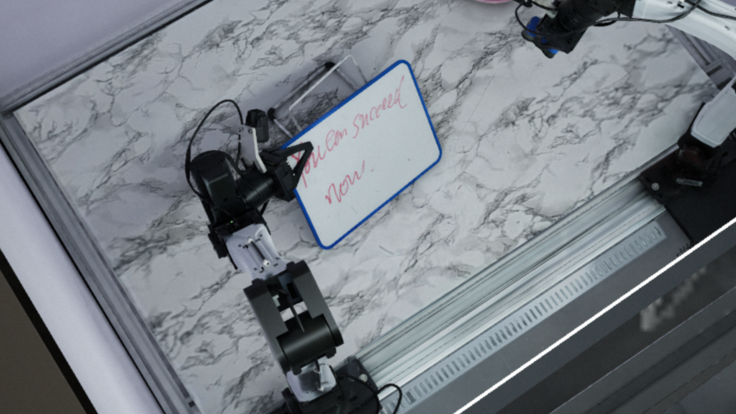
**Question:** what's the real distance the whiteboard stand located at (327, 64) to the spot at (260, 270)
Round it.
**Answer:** About 0.6 m, straight-line.

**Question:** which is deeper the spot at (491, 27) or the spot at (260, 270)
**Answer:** The spot at (491, 27) is the farther one.

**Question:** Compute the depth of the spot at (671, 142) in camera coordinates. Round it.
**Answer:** It's 2.0 m away.

